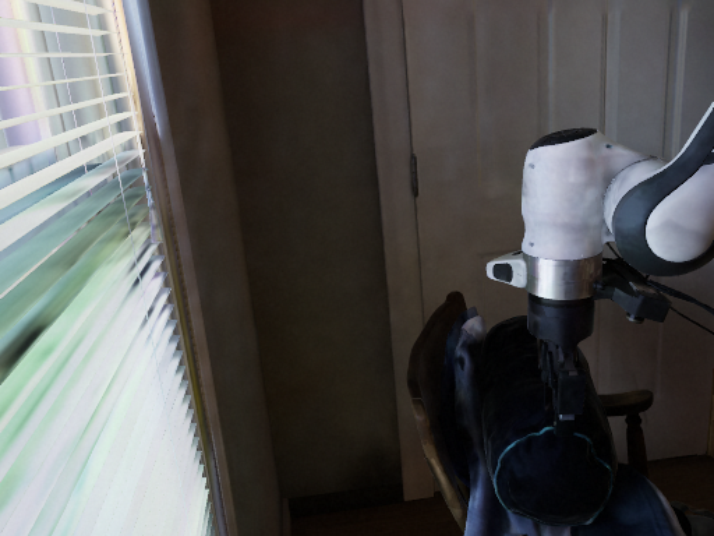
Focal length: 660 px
**closer one? pixel (618, 243) / pixel (693, 457)
Format: JSON**
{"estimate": "pixel (618, 243)"}

**Work out which of pixel (505, 462) and pixel (448, 374) is closer to the camera. Format: JSON**
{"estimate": "pixel (505, 462)"}

**I'm trying to figure out if pixel (430, 531) or pixel (541, 493) is closer to the camera. Which? Format: JSON**
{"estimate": "pixel (541, 493)"}

**What distance separates pixel (559, 159) from the camera (millimeters)? Format: JSON**
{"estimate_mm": 681}

**Estimate, in the real 3D scene, the distance from pixel (430, 531) to pixel (693, 457). Use millimeters. Format: JSON**
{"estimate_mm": 922}

**How far would I have to move to get from pixel (505, 462) to pixel (618, 243) in a straight line (millimeters)? Format: JSON**
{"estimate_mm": 350}

**Pixel (559, 159) to pixel (541, 493), how far (millimeters)? Format: JSON**
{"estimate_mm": 422}

